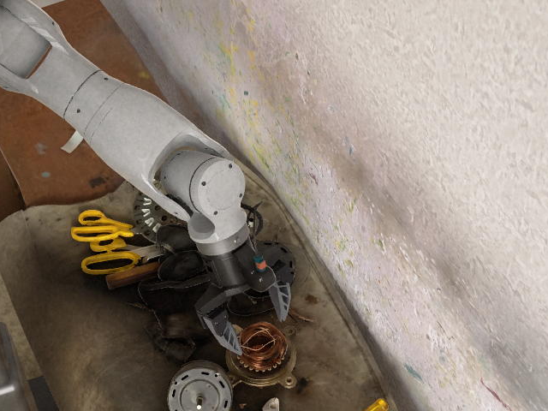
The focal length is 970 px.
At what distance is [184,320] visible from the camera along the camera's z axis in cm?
150.3

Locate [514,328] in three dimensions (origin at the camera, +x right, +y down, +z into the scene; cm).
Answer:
(27.5, 14.1, 111.7)

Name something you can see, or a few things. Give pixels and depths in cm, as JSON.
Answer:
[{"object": "yellow scissors", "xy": [117, 244], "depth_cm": 160.6}, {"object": "wooden tool handle", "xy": [125, 276], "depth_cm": 155.6}, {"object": "copper wound stator", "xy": [277, 354], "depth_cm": 140.4}]

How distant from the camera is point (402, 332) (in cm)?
141.1

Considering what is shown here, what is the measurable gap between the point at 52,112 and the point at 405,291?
32.70 inches

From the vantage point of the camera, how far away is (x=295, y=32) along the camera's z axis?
1374 mm

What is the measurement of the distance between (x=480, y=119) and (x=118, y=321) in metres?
0.729

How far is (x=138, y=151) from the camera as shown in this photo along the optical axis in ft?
4.039

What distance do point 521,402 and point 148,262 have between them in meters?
0.667

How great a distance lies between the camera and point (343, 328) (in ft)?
4.961

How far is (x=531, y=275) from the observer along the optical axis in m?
1.045

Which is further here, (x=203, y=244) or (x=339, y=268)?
(x=339, y=268)

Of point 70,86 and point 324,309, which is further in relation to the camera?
point 324,309

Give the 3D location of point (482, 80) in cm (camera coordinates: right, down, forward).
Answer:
(21.3, -12.8, 99.5)

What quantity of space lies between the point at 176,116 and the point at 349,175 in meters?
0.276

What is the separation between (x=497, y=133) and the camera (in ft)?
3.297

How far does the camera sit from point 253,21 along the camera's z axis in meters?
1.507
